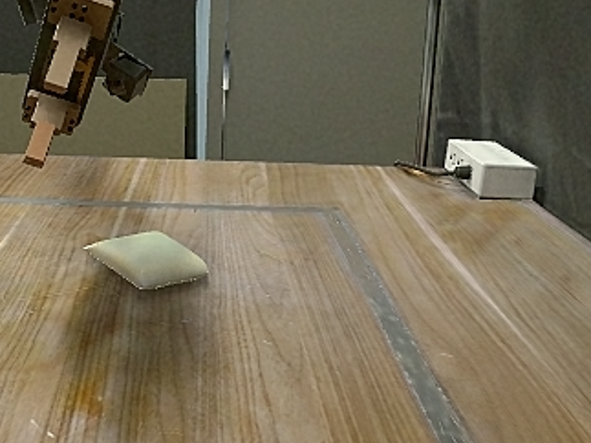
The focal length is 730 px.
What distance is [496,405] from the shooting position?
0.516m

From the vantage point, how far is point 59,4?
437 mm

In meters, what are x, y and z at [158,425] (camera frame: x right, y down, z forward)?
(-0.085, 0.125, 0.458)

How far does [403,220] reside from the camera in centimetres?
86.5

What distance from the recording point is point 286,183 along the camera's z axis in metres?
0.976

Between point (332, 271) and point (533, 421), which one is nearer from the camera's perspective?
point (533, 421)

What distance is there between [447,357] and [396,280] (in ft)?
0.451

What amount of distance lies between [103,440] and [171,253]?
0.245 metres

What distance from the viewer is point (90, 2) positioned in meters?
0.436

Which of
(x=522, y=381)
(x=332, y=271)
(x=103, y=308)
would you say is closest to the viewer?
(x=522, y=381)

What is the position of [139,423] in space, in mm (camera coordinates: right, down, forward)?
(-97, 124, 458)

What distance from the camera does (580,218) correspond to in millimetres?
876

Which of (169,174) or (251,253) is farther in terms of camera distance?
(169,174)

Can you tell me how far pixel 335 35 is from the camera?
2.218 meters

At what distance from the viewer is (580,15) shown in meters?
0.822

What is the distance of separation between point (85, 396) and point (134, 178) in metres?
0.510

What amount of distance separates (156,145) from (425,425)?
70.99 inches
